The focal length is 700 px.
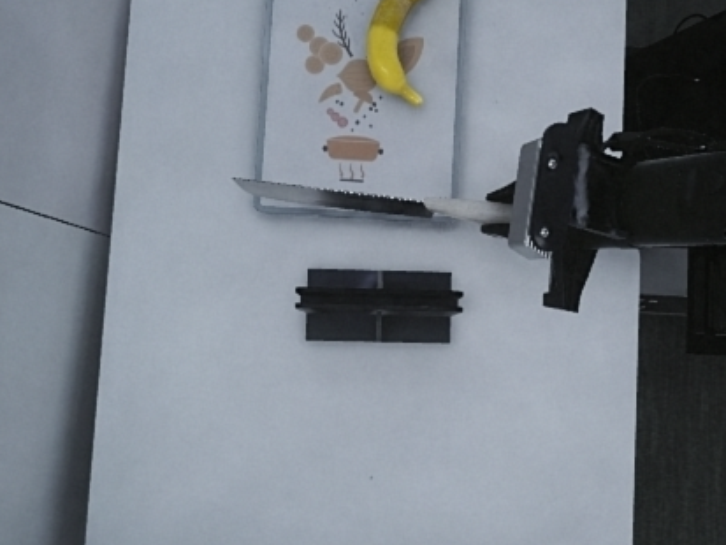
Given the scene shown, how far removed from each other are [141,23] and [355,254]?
1.165ft

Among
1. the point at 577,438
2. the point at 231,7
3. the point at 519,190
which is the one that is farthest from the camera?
the point at 231,7

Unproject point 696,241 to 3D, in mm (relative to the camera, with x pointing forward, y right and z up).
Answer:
(414, 204, 19)

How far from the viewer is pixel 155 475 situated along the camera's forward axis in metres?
0.755

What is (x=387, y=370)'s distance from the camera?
29.98 inches

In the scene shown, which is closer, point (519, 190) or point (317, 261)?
point (519, 190)

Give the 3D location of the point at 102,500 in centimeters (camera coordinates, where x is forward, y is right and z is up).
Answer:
(75.4, -27.8, -24.4)

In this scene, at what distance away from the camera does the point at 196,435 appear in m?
0.759

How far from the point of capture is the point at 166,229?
30.77 inches

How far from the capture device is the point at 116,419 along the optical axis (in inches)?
30.00

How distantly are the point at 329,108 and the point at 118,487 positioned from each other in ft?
1.546

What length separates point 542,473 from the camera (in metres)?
0.747

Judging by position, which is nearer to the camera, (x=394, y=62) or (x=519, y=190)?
(x=519, y=190)

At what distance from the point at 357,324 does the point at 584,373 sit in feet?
0.844

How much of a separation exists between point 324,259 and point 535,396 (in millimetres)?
278

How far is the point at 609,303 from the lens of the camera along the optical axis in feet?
2.506

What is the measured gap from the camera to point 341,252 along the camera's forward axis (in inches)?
30.52

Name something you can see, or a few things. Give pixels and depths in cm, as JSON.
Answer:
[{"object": "black knife stand", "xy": [392, 292], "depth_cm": 64.5}, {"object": "yellow banana", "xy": [387, 39], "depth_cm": 75.2}]
